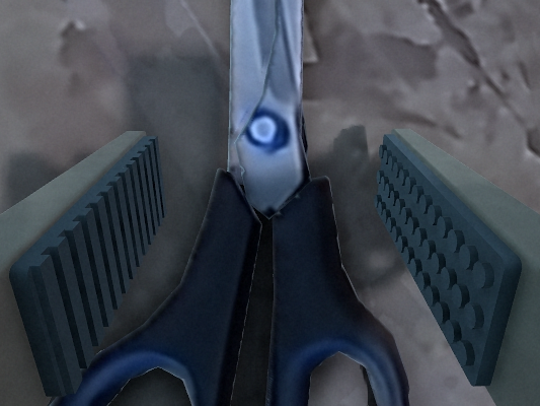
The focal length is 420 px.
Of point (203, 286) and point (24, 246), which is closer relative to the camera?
point (24, 246)

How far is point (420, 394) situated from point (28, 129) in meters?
0.132

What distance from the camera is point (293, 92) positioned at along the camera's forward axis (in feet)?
0.383

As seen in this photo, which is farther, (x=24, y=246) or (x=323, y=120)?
(x=323, y=120)

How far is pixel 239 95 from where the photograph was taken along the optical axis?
11.9cm

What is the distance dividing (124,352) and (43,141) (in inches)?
2.50

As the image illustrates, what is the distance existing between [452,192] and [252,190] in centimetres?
6.0

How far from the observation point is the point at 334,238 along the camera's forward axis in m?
0.110

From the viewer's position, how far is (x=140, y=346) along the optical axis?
0.107m

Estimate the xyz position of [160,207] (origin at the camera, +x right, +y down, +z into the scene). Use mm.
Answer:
(-25, 1, 96)

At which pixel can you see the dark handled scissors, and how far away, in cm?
(221, 274), 10.8 cm

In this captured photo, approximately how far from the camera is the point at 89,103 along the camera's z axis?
12.4 centimetres

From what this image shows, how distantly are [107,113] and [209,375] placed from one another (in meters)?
0.077

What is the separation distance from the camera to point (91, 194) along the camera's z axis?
0.211 ft

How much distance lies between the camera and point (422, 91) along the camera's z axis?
124mm

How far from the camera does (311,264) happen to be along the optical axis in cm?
10.8

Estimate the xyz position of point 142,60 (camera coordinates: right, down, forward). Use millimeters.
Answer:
(-37, -42, 126)
